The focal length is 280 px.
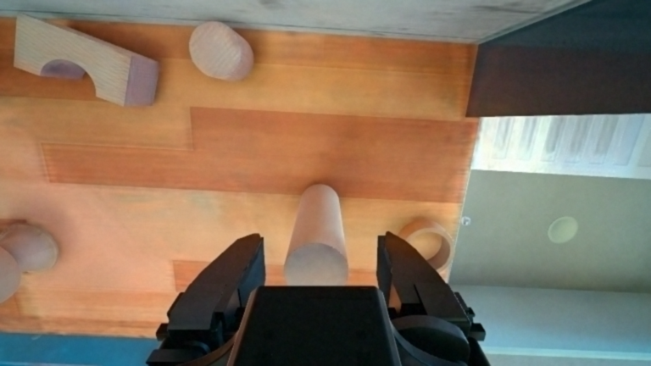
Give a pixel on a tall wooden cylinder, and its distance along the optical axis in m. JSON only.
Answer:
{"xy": [318, 267], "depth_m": 0.121}

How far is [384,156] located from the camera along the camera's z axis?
0.652 feet

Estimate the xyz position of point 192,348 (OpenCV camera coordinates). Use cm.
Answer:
(-3.8, 4.8, 8.0)

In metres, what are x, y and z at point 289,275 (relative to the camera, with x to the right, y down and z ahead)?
(-0.016, 0.041, 0.122)

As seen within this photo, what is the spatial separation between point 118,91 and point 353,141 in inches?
5.69

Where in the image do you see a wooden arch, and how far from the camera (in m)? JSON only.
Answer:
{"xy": [43, 58], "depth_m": 0.154}

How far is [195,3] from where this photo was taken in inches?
5.27

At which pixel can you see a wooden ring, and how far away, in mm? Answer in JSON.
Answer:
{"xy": [447, 254], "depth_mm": 206}

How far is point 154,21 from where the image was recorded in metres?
0.170

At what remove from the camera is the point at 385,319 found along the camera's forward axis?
52 millimetres

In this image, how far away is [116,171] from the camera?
202mm

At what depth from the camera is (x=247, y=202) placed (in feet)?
0.684

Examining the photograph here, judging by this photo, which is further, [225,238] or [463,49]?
[225,238]

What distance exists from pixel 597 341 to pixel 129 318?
0.425m

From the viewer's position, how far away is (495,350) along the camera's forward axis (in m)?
0.248

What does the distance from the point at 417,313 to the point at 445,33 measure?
0.495 feet

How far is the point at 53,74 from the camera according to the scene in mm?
164

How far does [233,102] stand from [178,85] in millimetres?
37

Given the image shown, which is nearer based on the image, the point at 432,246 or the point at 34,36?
the point at 34,36

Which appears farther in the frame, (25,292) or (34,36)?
(25,292)
